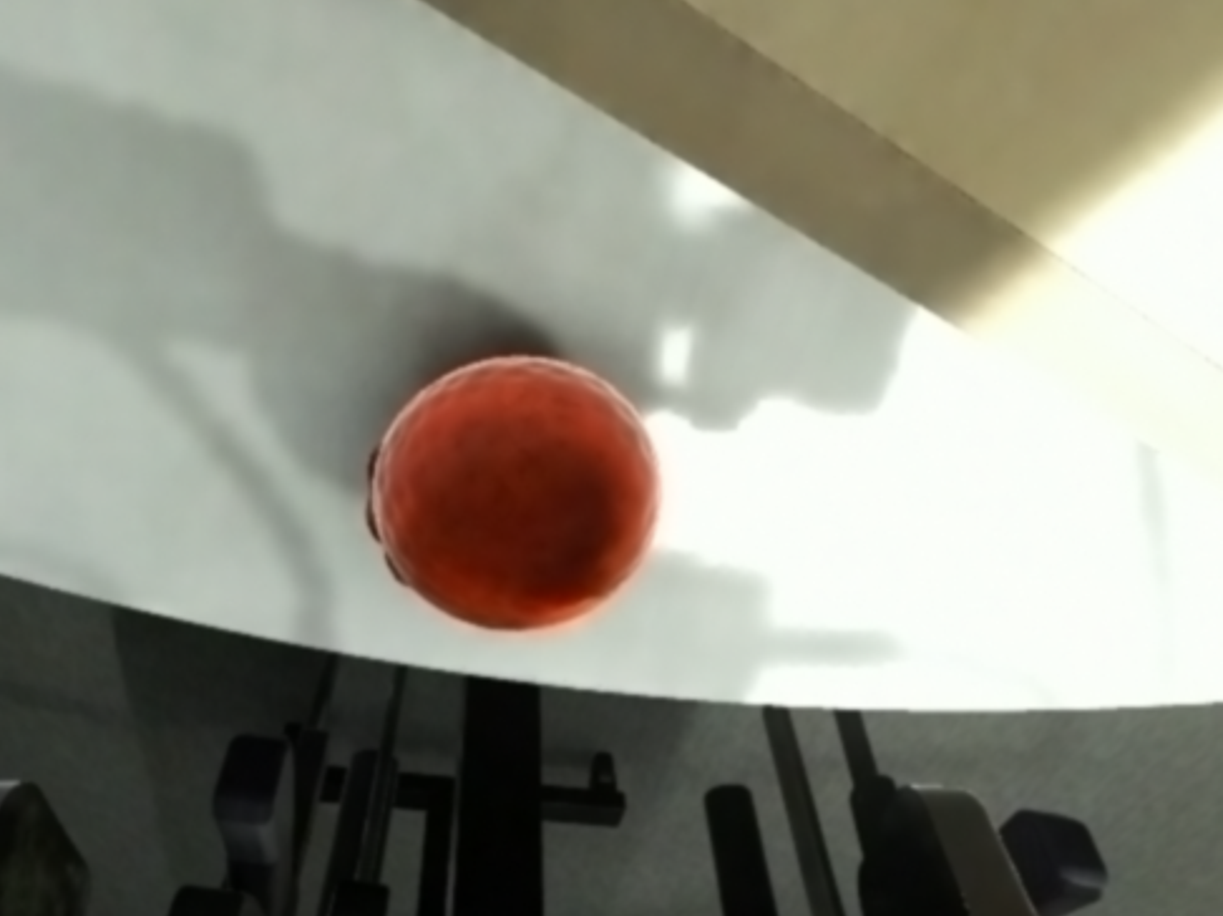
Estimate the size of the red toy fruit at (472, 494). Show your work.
Actual span ≈ 4.2 cm
Edge pixels: (370, 494), (661, 494)
Span in the image = 661 - 370 = 291 px
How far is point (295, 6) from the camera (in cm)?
10.8
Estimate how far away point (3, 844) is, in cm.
8.0
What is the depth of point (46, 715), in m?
1.43
